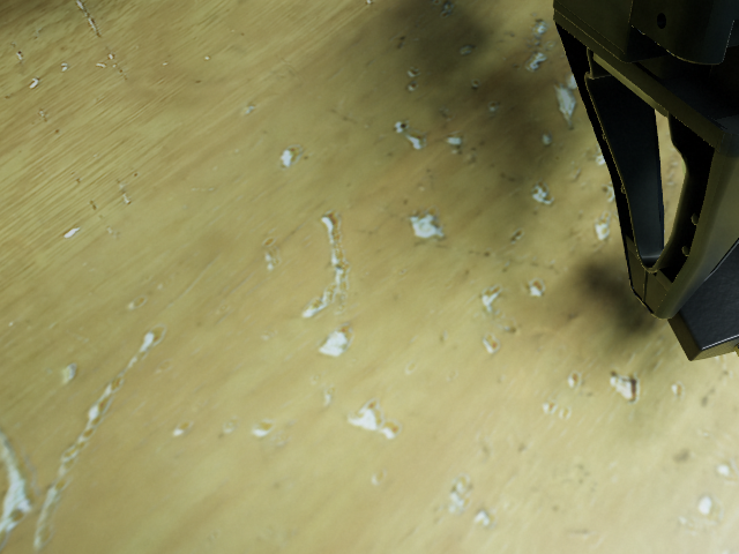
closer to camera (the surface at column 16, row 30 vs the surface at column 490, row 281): The surface at column 490, row 281.
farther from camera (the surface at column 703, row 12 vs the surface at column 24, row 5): The surface at column 24, row 5.
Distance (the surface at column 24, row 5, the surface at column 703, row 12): 26 cm.
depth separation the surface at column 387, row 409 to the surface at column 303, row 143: 4 cm.
